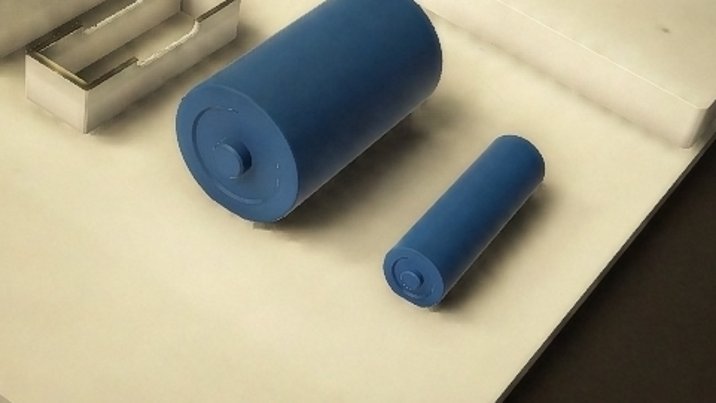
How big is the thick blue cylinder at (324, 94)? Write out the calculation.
Actual size ~ 6.5 cm
Edges: (195, 181), (431, 23)
Size in pixels = sqrt((431 - 195)**2 + (181 - 23)**2) = 284 px
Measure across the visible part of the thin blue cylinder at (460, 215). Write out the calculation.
Actual size ~ 1.5 cm
Edges: (440, 197), (490, 241)
Size in pixels = sqrt((490 - 440)**2 + (241 - 197)**2) = 67 px
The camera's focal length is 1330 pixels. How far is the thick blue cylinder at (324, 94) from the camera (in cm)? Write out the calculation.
Depth = focal length * actual size / size in pixels = 1330 * 6.5 / 284 = 30.4 cm
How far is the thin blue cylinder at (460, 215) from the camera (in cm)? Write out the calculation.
Depth = focal length * actual size / size in pixels = 1330 * 1.5 / 67 = 29.8 cm
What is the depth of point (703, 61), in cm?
35.1
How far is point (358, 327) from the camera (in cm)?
27.4
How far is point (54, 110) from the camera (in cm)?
30.0
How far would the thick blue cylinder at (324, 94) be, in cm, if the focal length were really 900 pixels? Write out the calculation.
Depth = focal length * actual size / size in pixels = 900 * 6.5 / 284 = 20.6 cm
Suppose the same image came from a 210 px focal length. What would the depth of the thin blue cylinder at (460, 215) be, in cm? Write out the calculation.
Depth = focal length * actual size / size in pixels = 210 * 1.5 / 67 = 4.7 cm
